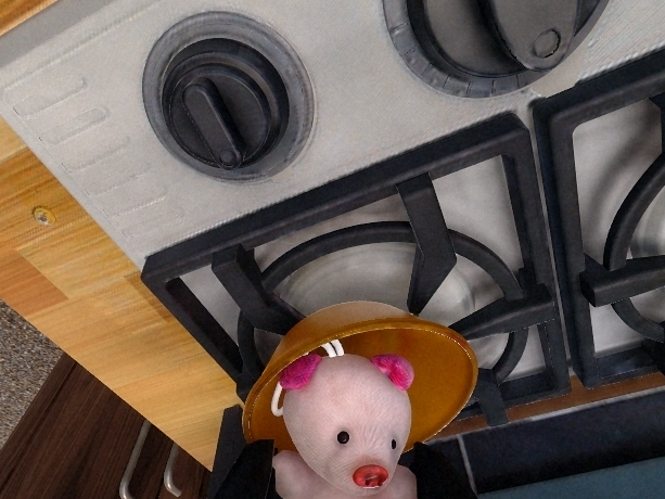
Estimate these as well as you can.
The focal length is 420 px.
**Question:** From where this photo was taken, how far away is the stove knob at (208, 104)?
(A) 0.102 meters (B) 0.016 meters (C) 0.029 meters (D) 0.054 meters
**Answer:** A

**Question:** From where this photo was taken, how far away is point (475, 244)?
(A) 0.230 meters (B) 0.139 meters
**Answer:** B

**Question:** From where this photo was taken, how far away is point (610, 163)?
(A) 0.137 meters (B) 0.076 meters (C) 0.248 meters
**Answer:** A

**Question:** From where this photo was taken, how far away is point (116, 356)?
(A) 0.997 meters (B) 0.207 meters (C) 0.454 meters (D) 0.094 meters
**Answer:** B

**Question:** From where this photo was taken, how far away is point (170, 14)?
(A) 0.416 meters (B) 0.110 meters (C) 0.214 meters
**Answer:** B

**Question:** From where this photo was taken, how far away is point (176, 209)?
(A) 0.032 meters (B) 0.068 meters (C) 0.144 meters (D) 0.308 meters
**Answer:** C

